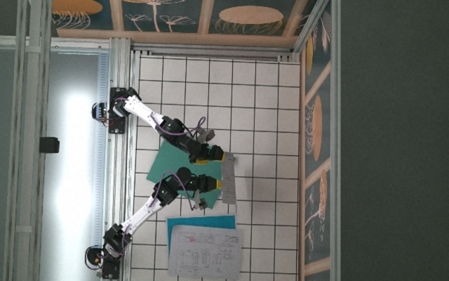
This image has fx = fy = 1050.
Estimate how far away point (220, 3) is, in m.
4.00
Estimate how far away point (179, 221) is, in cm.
439.8
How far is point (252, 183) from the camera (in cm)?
444.7
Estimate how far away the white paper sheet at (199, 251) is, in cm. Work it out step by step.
Real size ≈ 29.4 cm
Endpoints: (170, 249), (240, 255)
Size in pixels = √((240 − 170)² + (255 − 249)²) = 70 px
Depth = focal length × real size / size in pixels = 1050 × 29.4 / 70 = 441.0 cm
